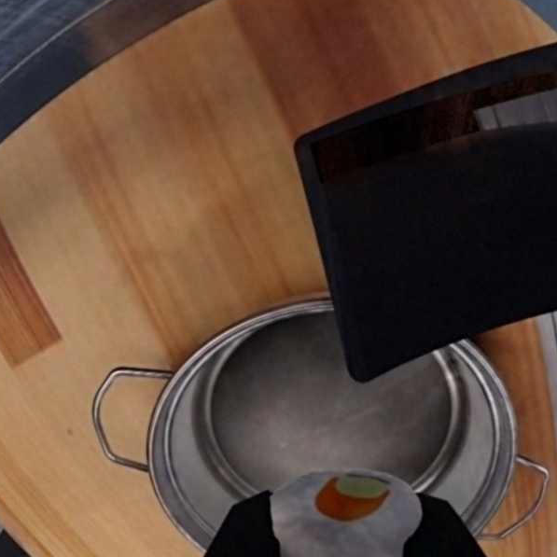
1. What's the range from the camera to the spot at <444, 544>? [inches] Answer in JSON.
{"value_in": 2.5}
2. How far into the scene is the spot at <287, 336>, counting from the camera? [inches] Answer in JSON.
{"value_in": 4.8}
3. For the log: distance between the spot at <103, 541> and the spot at <205, 269>? [inches] Answer in JSON.
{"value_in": 5.3}
4. Assess if the spot at <549, 401> is at a larger distance from the camera than the spot at <103, 541>. Answer in JSON.
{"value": false}
